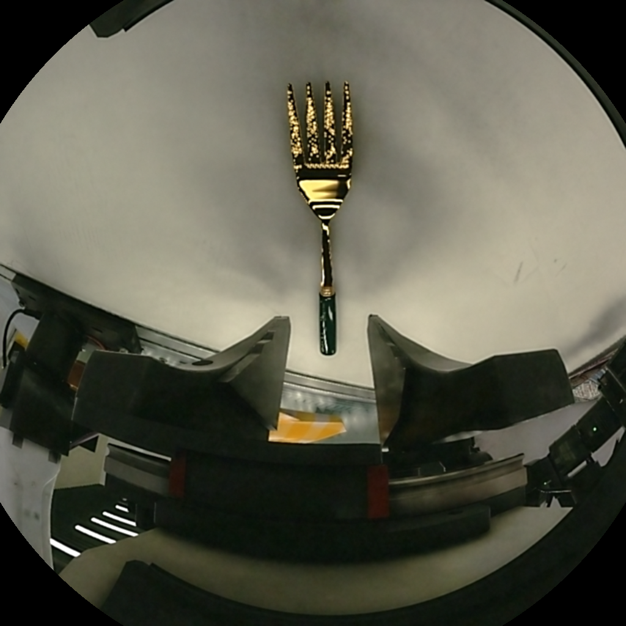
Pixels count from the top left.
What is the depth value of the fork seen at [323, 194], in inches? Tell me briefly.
The depth is 4.1 in.
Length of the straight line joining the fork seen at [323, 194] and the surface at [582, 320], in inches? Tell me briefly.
Roughly 12.2 in in a straight line.
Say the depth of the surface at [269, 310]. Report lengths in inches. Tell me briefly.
About 7.0 in from the camera.
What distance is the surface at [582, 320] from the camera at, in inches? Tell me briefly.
Roughly 6.5 in.
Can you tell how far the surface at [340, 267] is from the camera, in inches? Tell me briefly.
It's roughly 5.6 in from the lens.
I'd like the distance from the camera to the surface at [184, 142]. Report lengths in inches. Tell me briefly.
Roughly 3.3 in from the viewpoint.
